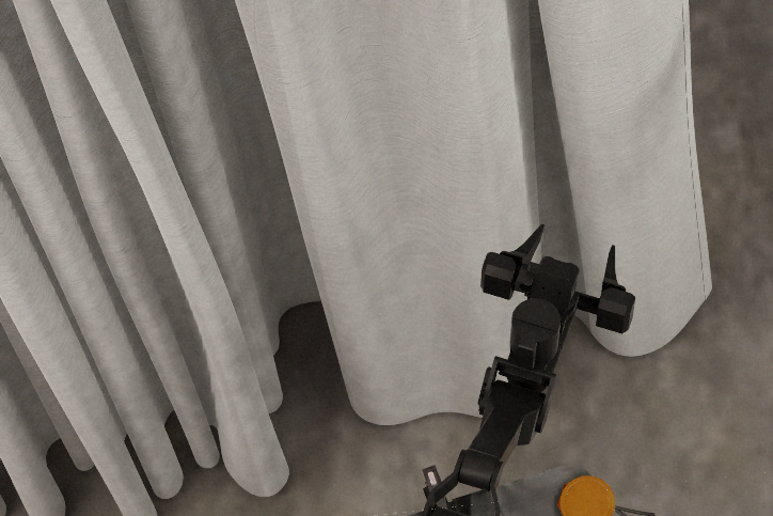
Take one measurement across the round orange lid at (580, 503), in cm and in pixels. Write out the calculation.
Real size: about 6.8 cm
Endpoints: (559, 503), (614, 503)
Apparent size = 614 - 559 = 55 px
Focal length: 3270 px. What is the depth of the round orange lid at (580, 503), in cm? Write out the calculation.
Distance from the camera = focal length * real size / apparent size = 3270 * 6.8 / 55 = 404.3 cm
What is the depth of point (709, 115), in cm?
512.1
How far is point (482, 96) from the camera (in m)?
3.82
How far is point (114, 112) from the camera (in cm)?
362.5
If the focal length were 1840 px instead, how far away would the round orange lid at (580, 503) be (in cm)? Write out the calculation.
Distance from the camera = focal length * real size / apparent size = 1840 * 6.8 / 55 = 227.5 cm
